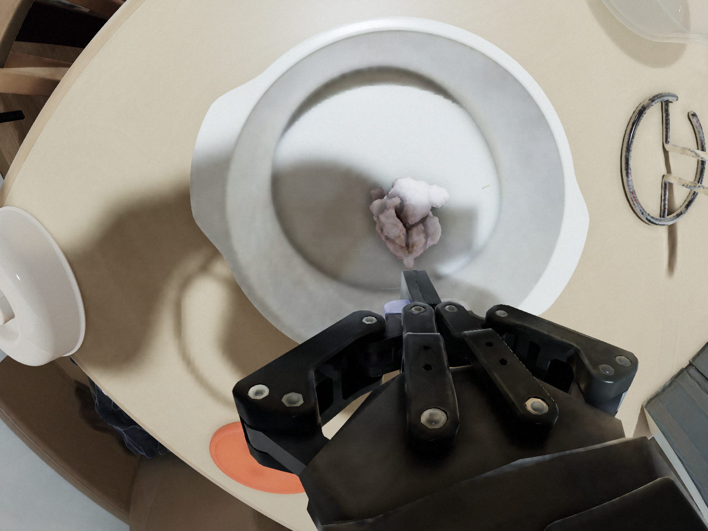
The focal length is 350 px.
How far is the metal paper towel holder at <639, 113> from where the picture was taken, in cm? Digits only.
21.9
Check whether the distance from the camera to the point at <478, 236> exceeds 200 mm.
yes
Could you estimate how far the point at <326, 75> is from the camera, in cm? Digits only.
20.8
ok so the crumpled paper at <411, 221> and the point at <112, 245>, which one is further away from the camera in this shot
point at <112, 245>
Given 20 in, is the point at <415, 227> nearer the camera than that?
yes
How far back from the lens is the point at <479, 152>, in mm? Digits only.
246
